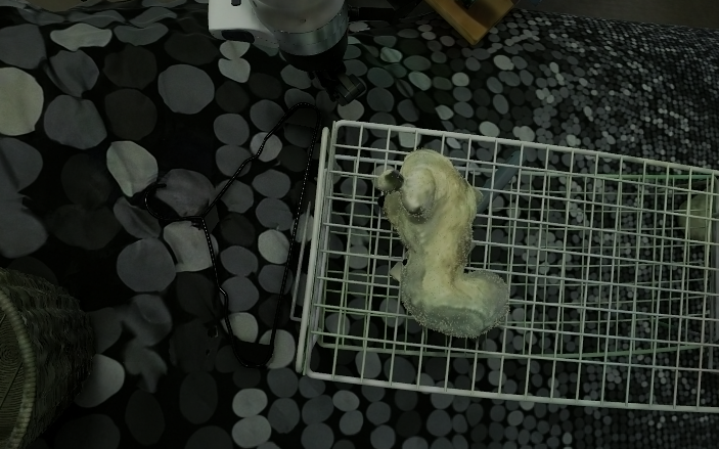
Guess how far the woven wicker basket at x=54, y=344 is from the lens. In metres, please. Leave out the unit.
0.656

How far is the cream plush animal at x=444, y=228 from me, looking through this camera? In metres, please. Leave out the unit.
0.464

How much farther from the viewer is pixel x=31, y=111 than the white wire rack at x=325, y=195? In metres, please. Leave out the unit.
0.320

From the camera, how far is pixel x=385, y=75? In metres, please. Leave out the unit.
0.908

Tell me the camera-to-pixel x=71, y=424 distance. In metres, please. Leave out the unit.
0.829

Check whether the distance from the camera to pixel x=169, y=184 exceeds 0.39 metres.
Yes

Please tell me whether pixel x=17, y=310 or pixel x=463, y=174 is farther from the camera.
pixel x=463, y=174

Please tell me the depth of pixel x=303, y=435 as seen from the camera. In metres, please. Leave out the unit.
0.860

